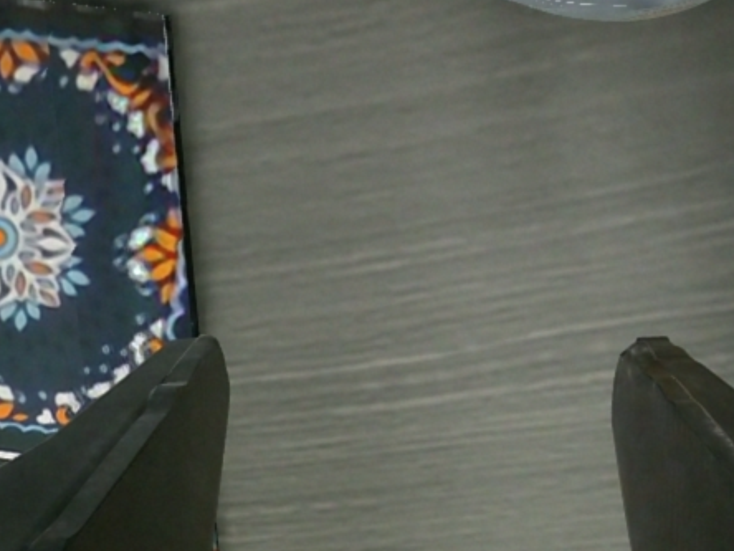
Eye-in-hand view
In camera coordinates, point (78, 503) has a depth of 0.098 meters.
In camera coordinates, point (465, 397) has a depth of 0.321 meters.
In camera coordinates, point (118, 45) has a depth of 0.318 meters.
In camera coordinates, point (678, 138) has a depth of 0.297 meters.
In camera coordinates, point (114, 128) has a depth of 0.322 meters.
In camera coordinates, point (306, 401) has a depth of 0.331 meters.
